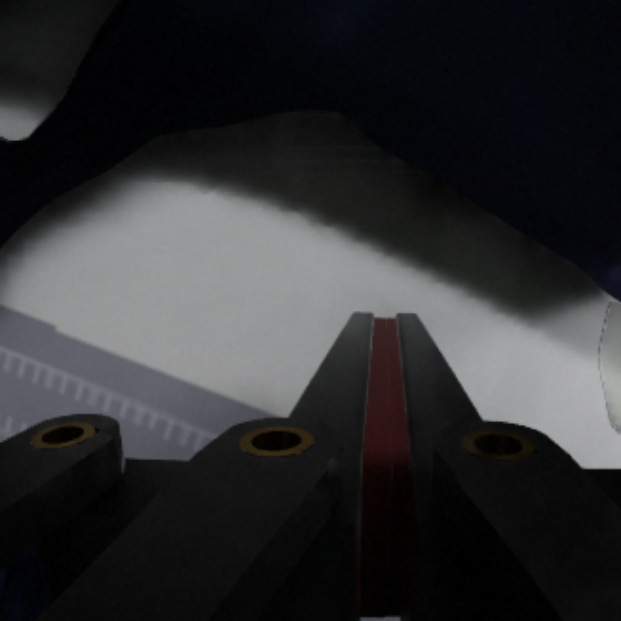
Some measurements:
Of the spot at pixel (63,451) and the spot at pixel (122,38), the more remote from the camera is the spot at pixel (122,38).
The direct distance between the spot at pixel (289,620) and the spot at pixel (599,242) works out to 0.12 m.
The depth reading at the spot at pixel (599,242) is 0.13 m.
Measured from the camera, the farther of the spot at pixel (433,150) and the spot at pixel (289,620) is the spot at pixel (433,150).
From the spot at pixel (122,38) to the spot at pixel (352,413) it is 0.11 m.
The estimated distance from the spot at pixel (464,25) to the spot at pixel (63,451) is 0.12 m.
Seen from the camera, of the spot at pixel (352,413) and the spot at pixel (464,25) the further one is the spot at pixel (464,25).
